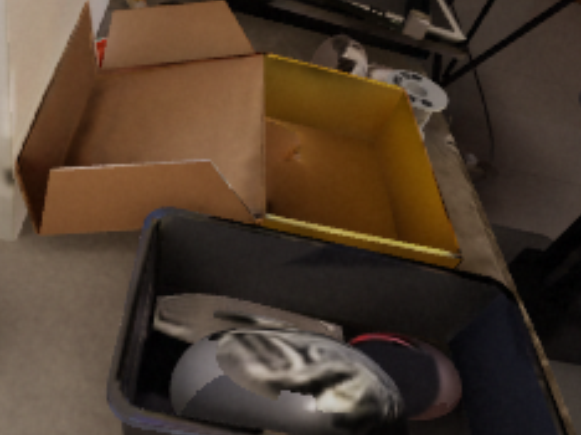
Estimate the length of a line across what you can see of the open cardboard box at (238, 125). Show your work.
True span ≈ 26.5 cm
Endpoints: (37, 110), (421, 140)
Span in the image = sqrt((421 - 37)^2 + (140 - 110)^2) = 385 px
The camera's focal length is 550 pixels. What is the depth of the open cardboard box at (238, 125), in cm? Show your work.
Depth = focal length * true span / span in the image = 550 * 26.5 / 385 = 37.9 cm
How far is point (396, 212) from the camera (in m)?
0.403
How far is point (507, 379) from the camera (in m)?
0.285
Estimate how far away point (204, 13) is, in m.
0.396
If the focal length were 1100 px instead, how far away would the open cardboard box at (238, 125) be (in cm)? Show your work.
Depth = focal length * true span / span in the image = 1100 * 26.5 / 385 = 75.7 cm
